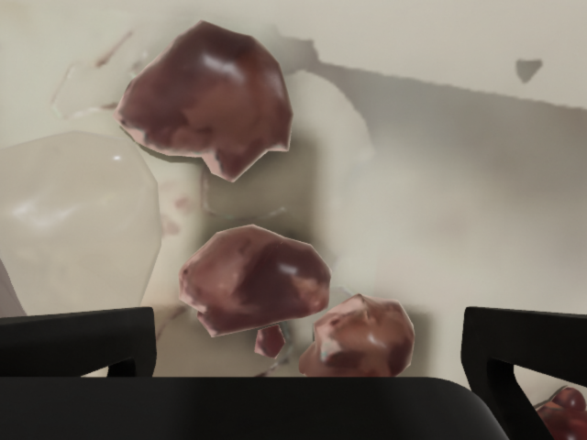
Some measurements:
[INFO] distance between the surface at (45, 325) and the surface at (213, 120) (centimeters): 9.3
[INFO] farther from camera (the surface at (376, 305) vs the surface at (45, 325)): surface at (376, 305)
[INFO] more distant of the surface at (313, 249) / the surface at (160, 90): surface at (313, 249)
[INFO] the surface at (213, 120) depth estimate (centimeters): 14.7
